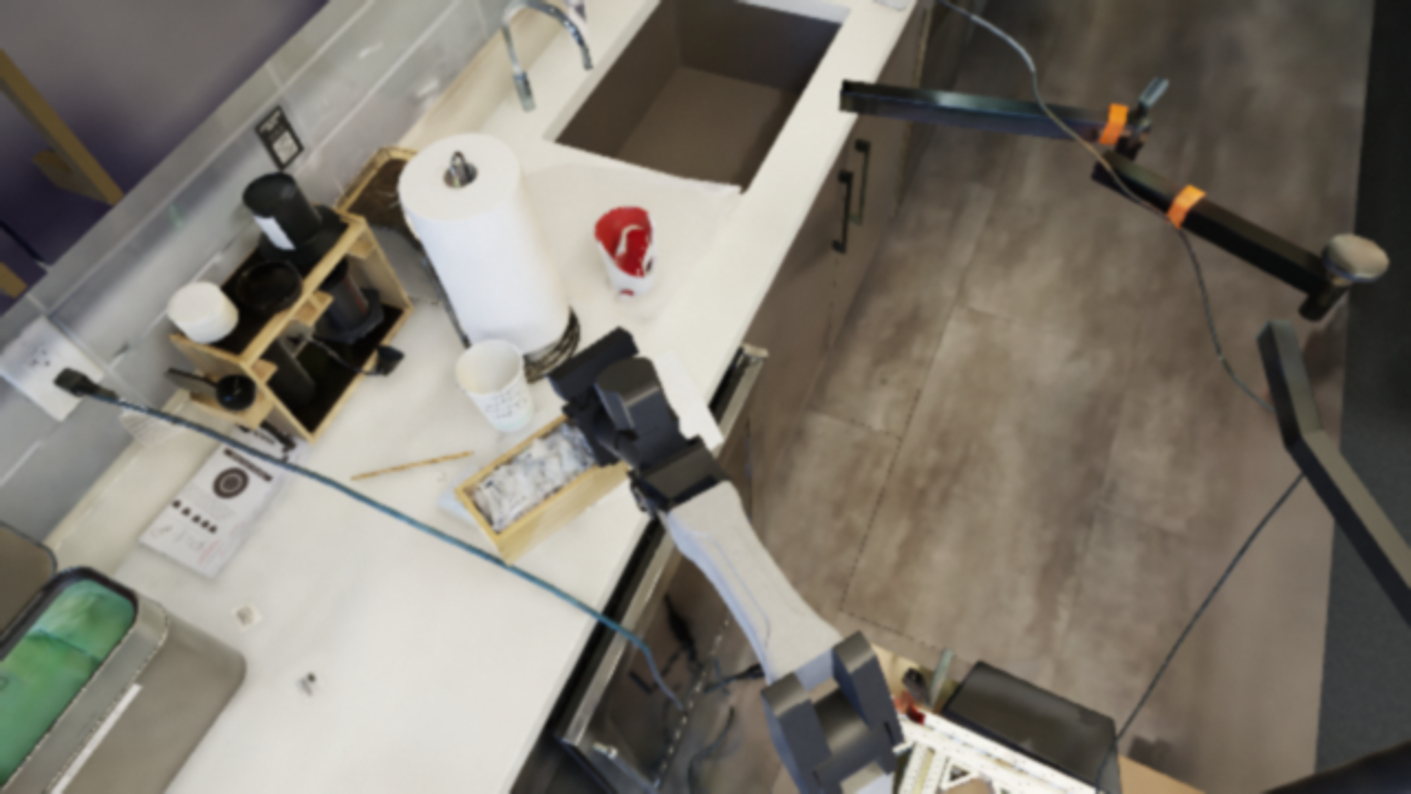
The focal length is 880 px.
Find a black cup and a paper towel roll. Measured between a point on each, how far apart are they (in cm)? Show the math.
Black cup: pixel (298, 239), depth ≈ 112.2 cm
Paper towel roll: pixel (486, 261), depth ≈ 105.0 cm
Difference across the image ≈ 26.0 cm
Depth difference = 112.2 − 105.0 = 7.2 cm
Total distance = √(difference across the image² + depth difference²) = √(26.0² + 7.2²) = 27.0 cm
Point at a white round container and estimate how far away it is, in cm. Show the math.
Location: (188, 305)
Opposite edges: (179, 289), (225, 335)
Span in the image = √((225 − 179)² + (335 − 289)²) = 65 px
True span ≈ 7.5 cm
Distance from the camera = focal length × true span / span in the image = 880 × 7.5 / 65 = 101.5 cm
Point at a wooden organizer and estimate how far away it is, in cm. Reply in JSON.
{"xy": [243, 402], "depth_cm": 106.0}
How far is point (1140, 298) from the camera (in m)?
2.33
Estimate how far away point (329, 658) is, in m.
1.05
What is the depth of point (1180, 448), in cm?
209.1
